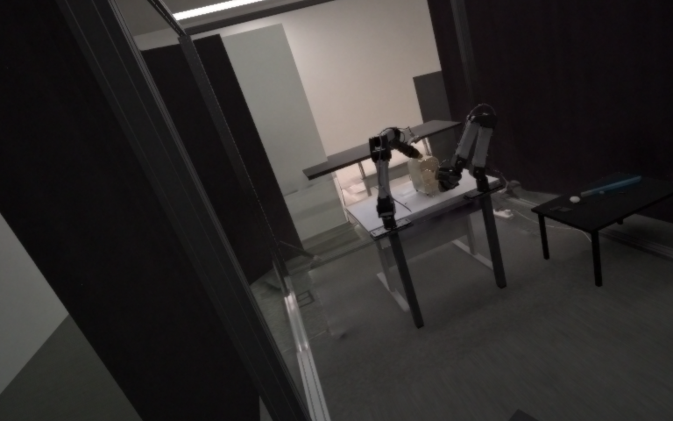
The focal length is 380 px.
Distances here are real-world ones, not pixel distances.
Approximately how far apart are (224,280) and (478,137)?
1.441m

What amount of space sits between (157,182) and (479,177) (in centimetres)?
150.0

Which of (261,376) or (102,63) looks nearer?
(102,63)

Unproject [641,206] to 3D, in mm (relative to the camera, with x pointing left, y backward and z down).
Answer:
(-1541, -1725, -22)

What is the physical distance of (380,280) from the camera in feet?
8.412

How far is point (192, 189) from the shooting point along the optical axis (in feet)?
2.648

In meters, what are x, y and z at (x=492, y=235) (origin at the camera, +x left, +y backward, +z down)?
(-0.858, -1.964, 0.134)

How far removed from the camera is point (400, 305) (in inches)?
87.55

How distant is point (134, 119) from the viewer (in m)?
0.755

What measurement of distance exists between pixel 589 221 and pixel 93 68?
2.015 metres

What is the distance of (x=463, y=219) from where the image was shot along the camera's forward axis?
7.791 ft

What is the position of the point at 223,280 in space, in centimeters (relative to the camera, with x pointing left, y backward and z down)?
(24.0, -86.8, 15.2)

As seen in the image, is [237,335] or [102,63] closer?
[102,63]

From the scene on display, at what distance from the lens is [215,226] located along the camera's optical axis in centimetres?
83.6

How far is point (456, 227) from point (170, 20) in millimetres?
1986

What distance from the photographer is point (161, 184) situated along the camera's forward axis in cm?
79.8

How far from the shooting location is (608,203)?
1.853 m

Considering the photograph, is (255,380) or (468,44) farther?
(468,44)

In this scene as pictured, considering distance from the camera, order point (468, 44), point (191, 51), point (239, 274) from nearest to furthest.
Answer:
point (239, 274) < point (191, 51) < point (468, 44)

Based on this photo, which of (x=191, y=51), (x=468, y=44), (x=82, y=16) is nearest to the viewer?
(x=82, y=16)

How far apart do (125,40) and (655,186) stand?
7.847ft

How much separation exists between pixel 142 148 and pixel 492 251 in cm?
177.2

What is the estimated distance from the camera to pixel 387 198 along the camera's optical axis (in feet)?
5.903
